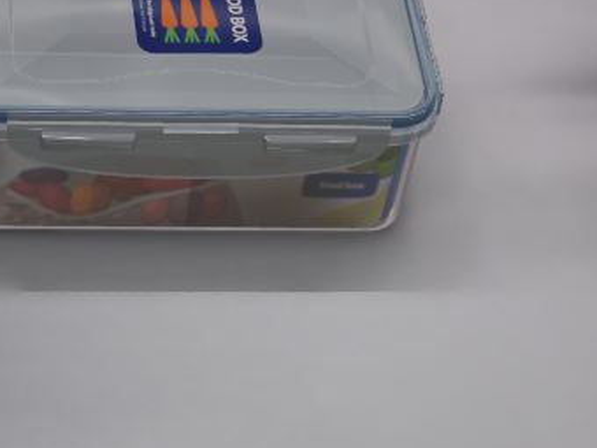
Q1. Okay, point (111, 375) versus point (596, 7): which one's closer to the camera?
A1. Point (111, 375).

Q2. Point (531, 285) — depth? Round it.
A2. About 99 cm.

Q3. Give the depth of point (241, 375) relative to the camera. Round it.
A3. About 94 cm.

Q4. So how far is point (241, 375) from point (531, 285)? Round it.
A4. About 13 cm.

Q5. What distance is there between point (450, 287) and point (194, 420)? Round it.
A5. About 13 cm.

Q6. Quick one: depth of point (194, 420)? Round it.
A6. About 92 cm.

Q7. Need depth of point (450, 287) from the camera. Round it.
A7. About 99 cm.

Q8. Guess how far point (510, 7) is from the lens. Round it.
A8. About 112 cm.

